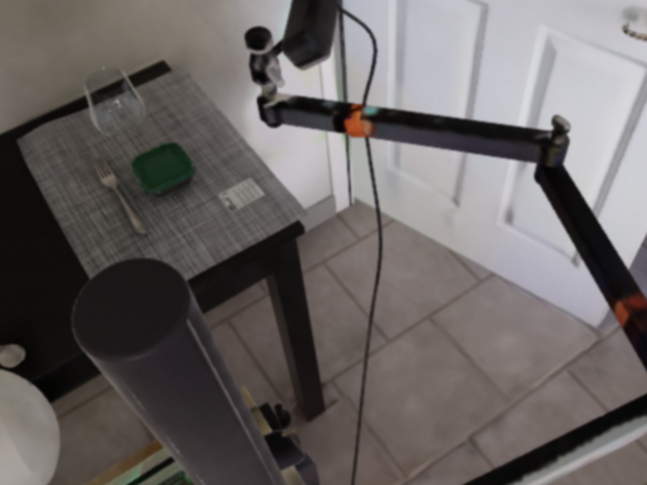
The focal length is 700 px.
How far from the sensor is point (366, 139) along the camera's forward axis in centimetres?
62.9

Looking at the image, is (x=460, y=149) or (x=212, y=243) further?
(x=212, y=243)

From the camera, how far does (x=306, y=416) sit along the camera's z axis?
166.2 cm

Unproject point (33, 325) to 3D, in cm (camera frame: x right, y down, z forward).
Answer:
(-41.8, 11.9, 102.1)

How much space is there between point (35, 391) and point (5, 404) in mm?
35

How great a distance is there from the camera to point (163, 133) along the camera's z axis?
1.233 metres

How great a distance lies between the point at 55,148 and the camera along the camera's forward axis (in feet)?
4.012

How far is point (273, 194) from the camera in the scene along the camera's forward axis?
1.131m

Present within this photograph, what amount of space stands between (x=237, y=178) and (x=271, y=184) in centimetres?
5.9

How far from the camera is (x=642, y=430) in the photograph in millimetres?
498

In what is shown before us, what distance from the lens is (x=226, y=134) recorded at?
3.998 feet

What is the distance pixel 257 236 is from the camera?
1085 millimetres

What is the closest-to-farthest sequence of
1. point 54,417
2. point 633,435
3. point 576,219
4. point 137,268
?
point 137,268 → point 633,435 → point 54,417 → point 576,219

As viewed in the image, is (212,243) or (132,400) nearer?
(132,400)

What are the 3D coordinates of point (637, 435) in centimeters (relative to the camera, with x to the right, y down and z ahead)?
(22.6, 13.9, 50.4)

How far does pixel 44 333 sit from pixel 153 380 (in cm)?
92.1

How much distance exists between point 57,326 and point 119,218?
20.1 cm
